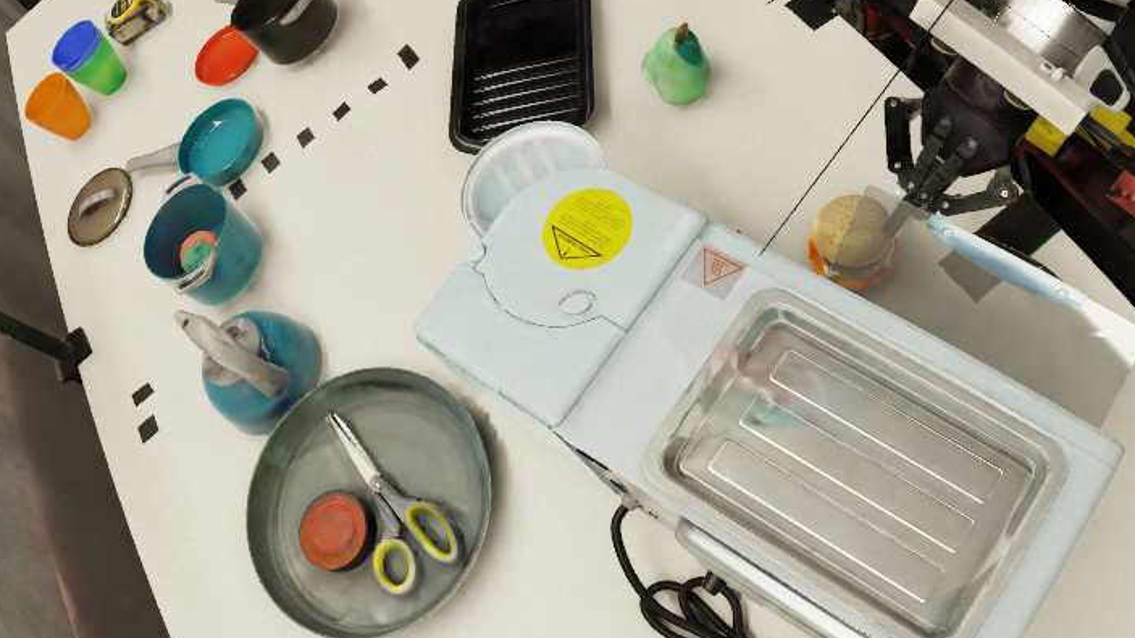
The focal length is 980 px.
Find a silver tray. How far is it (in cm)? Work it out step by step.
Pixel: (843, 490)
Edge pixels: (701, 368), (1016, 566)
Size in the image = sqrt((1016 - 701)^2 + (566 - 368)^2) = 372 px
Actual size ≈ 22.8 cm
Distance from the camera = focal length * actual size / size in the image = 980 * 22.8 / 372 = 60.1 cm
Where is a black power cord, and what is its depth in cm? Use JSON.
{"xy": [730, 637], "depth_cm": 74.8}
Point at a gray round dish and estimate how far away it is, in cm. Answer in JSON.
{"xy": [414, 435], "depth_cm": 87.1}
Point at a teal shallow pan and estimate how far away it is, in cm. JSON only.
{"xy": [218, 134], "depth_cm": 106.5}
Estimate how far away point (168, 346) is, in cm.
97.8
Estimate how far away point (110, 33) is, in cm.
114.7
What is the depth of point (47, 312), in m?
1.572
